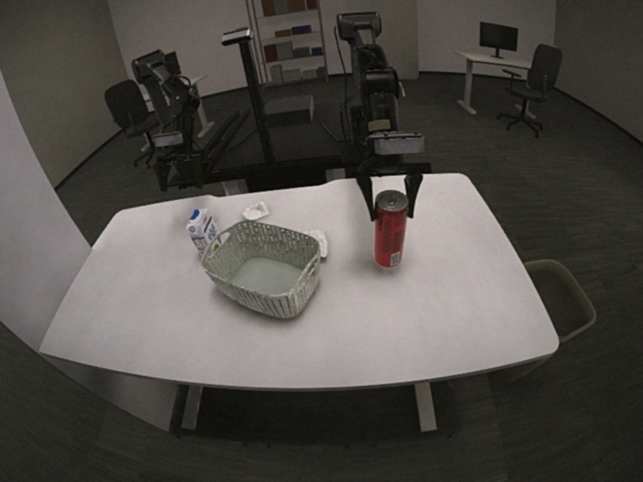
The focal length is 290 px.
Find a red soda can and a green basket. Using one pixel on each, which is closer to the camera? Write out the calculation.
Red soda can: at (390, 248), depth ≈ 50.6 cm
Green basket: at (257, 285), depth ≈ 58.4 cm
Comparison: 50.6 < 58.4
Closer: red soda can
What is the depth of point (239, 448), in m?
0.94
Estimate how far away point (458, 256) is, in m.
0.58
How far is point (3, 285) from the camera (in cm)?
40.5
